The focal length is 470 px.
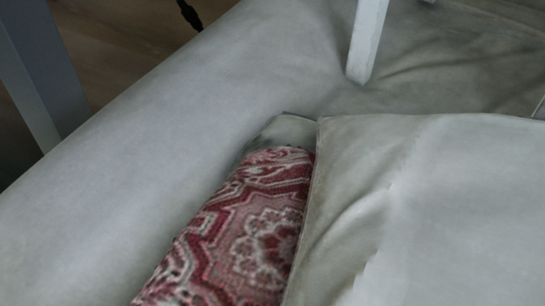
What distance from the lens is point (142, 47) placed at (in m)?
1.363

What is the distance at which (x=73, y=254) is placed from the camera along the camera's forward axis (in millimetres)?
437

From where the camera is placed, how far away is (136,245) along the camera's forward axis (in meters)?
0.463

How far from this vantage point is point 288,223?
37.8 centimetres

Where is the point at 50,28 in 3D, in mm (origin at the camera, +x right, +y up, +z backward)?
(-308, 173, -646)

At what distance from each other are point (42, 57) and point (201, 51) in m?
0.222

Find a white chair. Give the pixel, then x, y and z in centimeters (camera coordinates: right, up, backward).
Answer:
[367,23], at (11.7, 16.1, -58.1)

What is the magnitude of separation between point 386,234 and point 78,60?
4.113ft

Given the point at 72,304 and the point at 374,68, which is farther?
the point at 374,68

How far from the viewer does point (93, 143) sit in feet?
1.712

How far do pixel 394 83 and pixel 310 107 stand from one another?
5.05 inches

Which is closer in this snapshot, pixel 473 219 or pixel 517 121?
pixel 473 219

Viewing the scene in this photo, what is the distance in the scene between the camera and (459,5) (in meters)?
0.819

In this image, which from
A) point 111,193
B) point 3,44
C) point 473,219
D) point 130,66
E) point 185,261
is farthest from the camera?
point 130,66

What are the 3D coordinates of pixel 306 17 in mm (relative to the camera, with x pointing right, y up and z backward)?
(49, 198, -682)

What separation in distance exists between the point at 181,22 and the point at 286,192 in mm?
1167

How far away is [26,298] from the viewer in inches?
16.22

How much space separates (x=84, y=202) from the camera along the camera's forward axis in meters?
0.463
